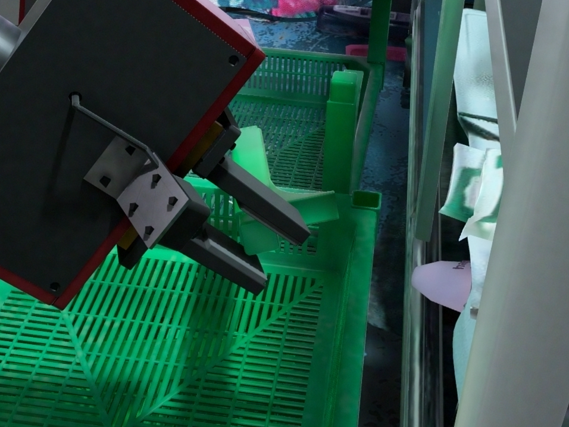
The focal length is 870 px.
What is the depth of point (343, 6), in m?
1.219
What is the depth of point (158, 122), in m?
0.366
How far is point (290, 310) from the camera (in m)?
0.621
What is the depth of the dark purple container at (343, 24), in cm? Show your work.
Physical size ≈ 3.9 cm
Opposite edges: (342, 34), (345, 6)
Size in the image = sqrt((345 - 342)^2 + (34 - 6)^2) = 28 px
Distance from the camera = focal length * physical size / size in the image = 870 * 3.9 / 28 = 121.2 cm
